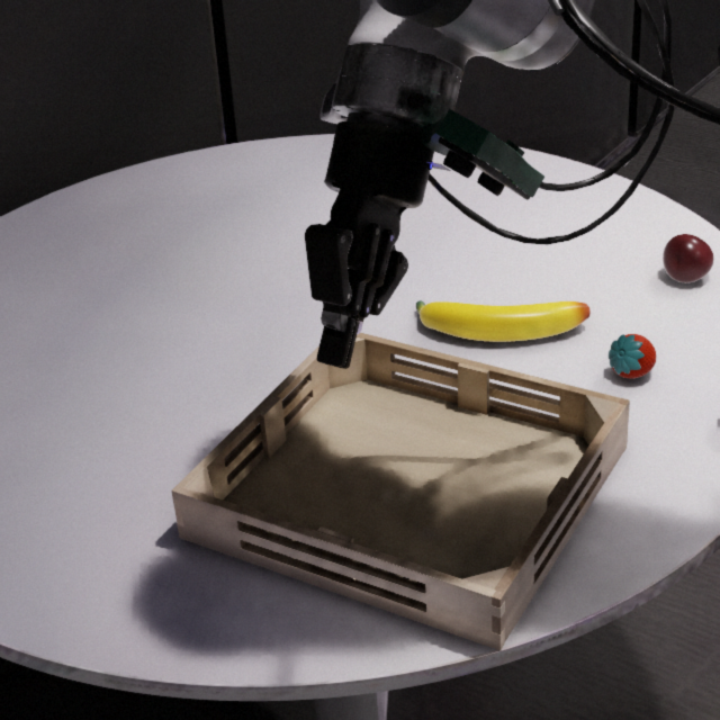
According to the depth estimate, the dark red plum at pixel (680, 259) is 1.43 m from the camera.
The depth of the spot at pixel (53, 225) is 1.65 m.
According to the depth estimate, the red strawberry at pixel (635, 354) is 1.28 m from the camera.
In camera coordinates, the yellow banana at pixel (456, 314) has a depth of 1.36 m.
